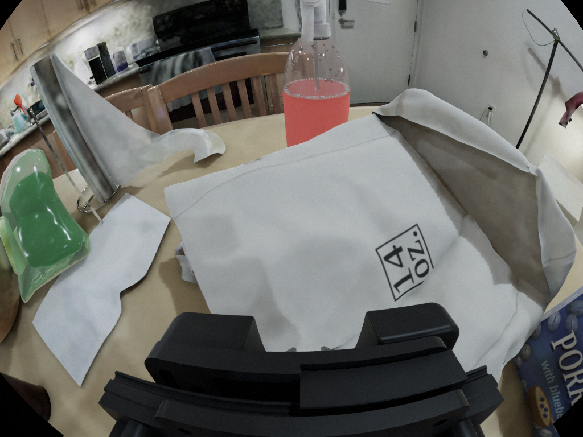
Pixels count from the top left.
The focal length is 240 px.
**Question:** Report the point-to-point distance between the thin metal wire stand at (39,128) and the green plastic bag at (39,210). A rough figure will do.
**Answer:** They're about 12 centimetres apart.

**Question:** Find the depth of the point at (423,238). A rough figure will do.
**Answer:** 19 centimetres or so.

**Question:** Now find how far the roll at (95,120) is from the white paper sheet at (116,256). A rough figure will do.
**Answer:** That's roughly 21 centimetres.

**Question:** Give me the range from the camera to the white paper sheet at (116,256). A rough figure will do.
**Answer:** Close to 27 centimetres.

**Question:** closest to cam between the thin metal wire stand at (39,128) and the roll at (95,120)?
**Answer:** The thin metal wire stand is closer to the camera.

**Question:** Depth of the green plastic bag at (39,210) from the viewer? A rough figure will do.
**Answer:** Close to 21 centimetres.

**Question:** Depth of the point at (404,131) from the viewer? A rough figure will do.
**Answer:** The point at (404,131) sits about 29 centimetres away.

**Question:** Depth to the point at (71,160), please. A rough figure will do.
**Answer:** 56 centimetres.

